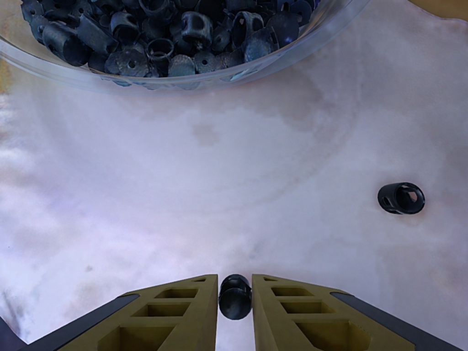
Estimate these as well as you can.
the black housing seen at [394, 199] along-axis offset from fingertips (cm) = 1.4
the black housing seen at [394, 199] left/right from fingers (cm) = right 8.0
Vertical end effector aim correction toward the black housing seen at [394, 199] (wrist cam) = up
